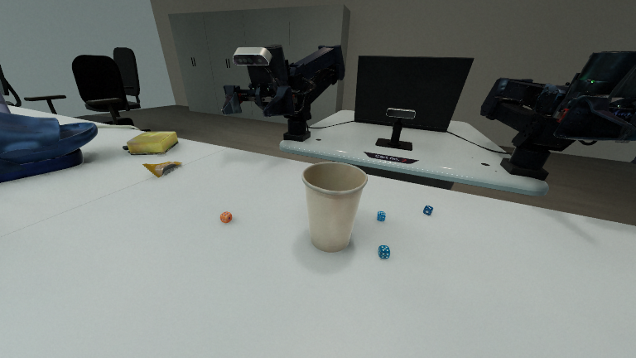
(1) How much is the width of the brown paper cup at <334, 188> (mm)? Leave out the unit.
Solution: 60
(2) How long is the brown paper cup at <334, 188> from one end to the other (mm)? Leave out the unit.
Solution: 110
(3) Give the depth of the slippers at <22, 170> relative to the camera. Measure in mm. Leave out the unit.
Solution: 384
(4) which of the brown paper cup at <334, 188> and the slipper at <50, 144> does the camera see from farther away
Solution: slipper
